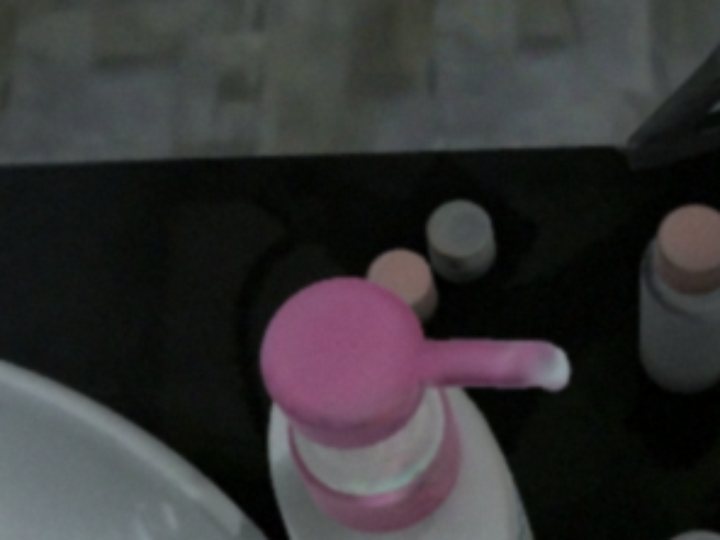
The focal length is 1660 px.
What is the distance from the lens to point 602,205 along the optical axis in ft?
2.010

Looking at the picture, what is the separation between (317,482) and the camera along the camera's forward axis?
352 millimetres

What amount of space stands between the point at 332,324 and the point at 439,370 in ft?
0.073

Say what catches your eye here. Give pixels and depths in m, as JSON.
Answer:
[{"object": "pink cap", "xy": [684, 268], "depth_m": 0.498}, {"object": "grey cap", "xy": [456, 244], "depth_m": 0.591}]

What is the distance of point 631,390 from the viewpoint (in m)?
0.579

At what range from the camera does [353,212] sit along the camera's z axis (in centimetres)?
62.6

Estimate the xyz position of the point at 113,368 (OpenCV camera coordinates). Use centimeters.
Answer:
(-9.0, 3.6, 61.2)

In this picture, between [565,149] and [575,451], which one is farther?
[565,149]

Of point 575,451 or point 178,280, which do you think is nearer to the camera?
point 575,451

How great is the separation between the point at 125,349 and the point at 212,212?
0.204ft

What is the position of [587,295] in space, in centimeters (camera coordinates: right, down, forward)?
(8.2, 0.9, 59.8)

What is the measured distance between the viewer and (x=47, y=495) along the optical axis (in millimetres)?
492

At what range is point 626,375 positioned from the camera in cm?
58.2

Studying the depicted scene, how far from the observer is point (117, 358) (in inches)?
24.13

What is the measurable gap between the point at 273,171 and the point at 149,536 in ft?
0.689

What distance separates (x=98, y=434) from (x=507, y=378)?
0.180m

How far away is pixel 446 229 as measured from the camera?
1.950 feet
